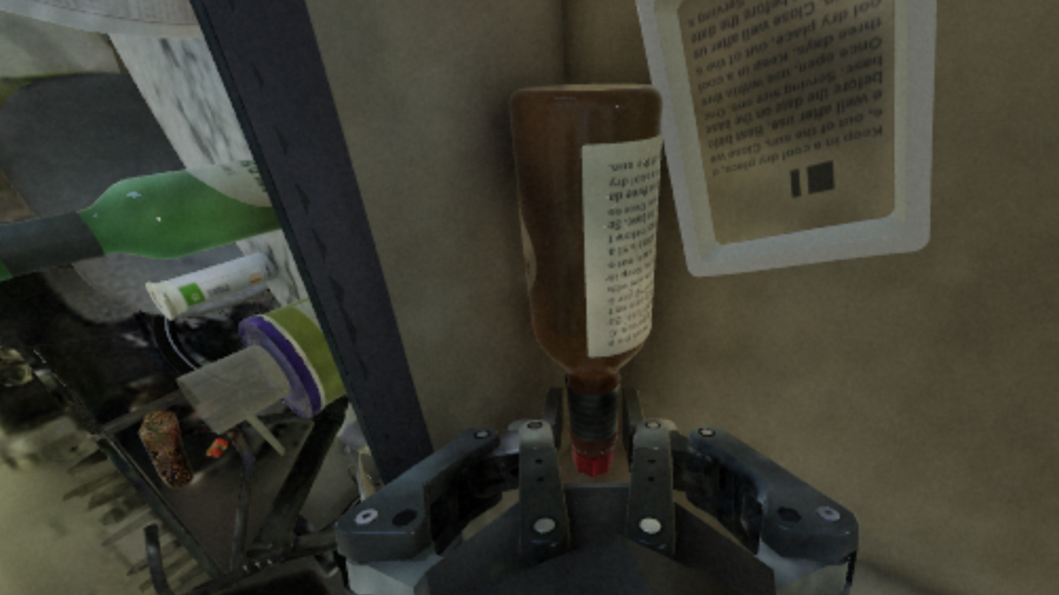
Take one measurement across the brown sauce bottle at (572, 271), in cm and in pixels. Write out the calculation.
Actual size ≈ 4.8 cm
Edges: (525, 271), (653, 271)
Size in the image = 653 - 525 = 128 px
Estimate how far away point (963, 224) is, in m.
0.13
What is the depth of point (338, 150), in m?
0.11
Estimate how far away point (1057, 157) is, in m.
0.11
